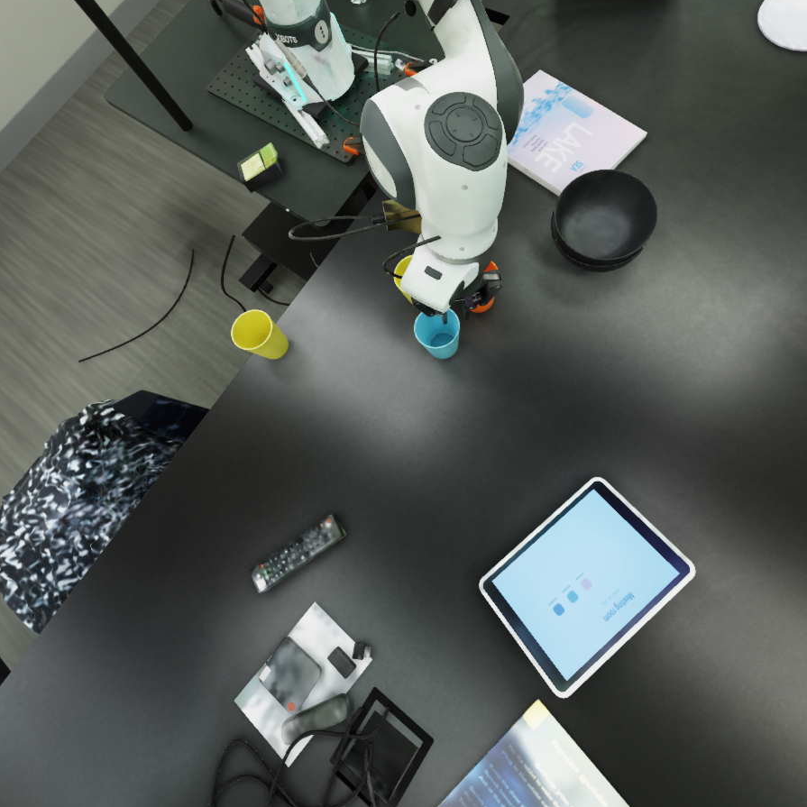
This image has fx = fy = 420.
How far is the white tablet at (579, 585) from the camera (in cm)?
61.0
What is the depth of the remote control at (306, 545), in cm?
68.7
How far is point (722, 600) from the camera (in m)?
0.630
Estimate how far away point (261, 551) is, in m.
0.738
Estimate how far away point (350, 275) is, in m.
0.853
